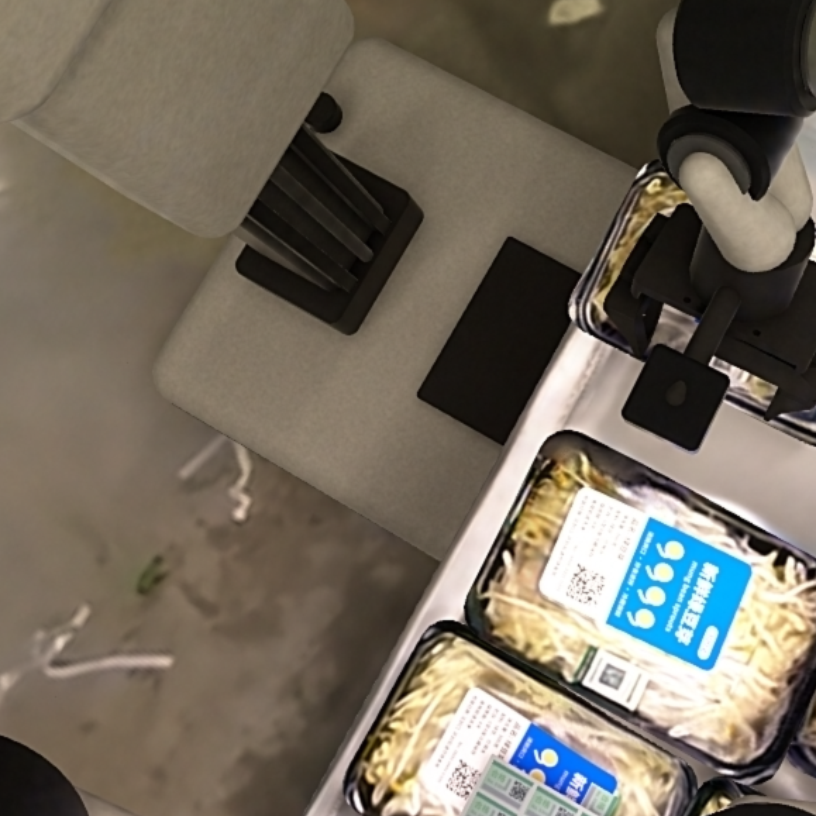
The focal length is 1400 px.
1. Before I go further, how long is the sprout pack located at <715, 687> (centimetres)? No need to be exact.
19 centimetres
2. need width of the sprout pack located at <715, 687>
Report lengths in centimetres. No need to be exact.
12 centimetres
